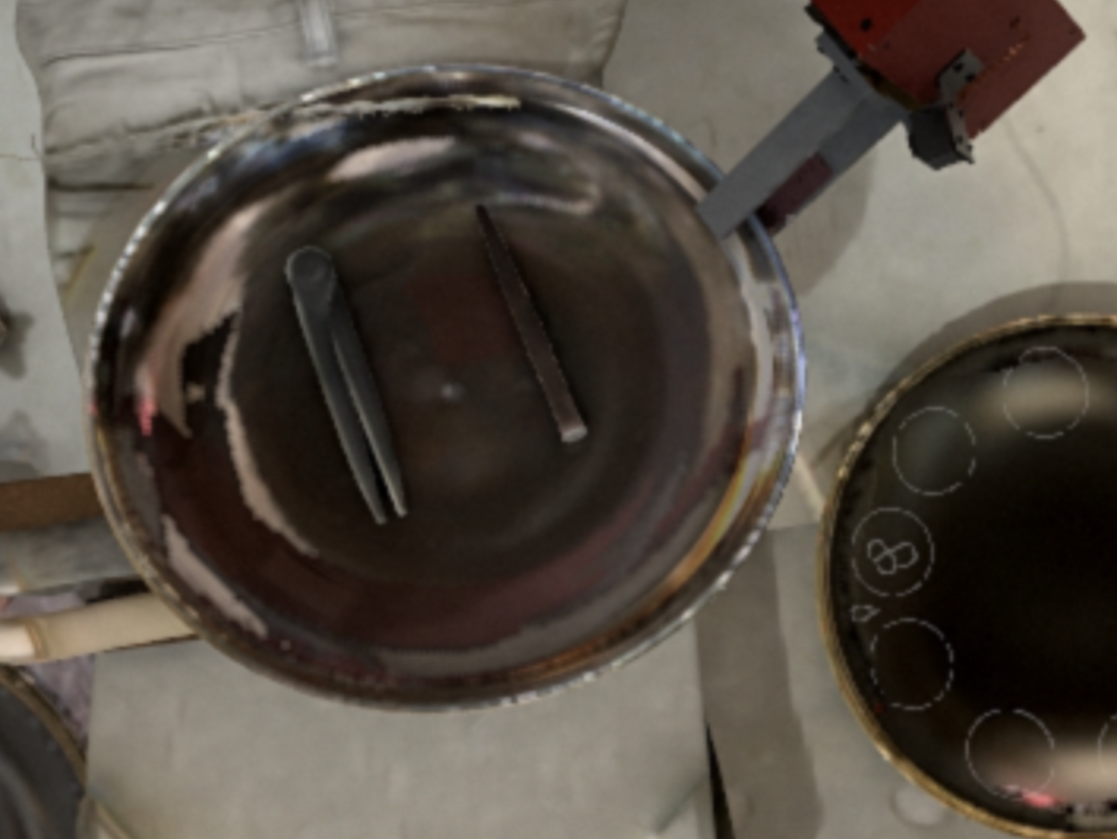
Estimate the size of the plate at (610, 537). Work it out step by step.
Actual span ≈ 32.5 cm
Edges: (82, 389), (803, 389)
Span in the image = 803 - 82 = 721 px
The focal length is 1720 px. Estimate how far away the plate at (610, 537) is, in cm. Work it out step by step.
Distance = focal length · actual span / span in the image = 1720 · 32.5 / 721 = 77.5 cm
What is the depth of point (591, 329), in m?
0.816
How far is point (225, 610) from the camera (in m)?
0.741
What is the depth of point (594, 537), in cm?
77.3
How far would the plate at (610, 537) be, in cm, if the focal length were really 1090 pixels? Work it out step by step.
Distance = focal length · actual span / span in the image = 1090 · 32.5 / 721 = 49.1 cm
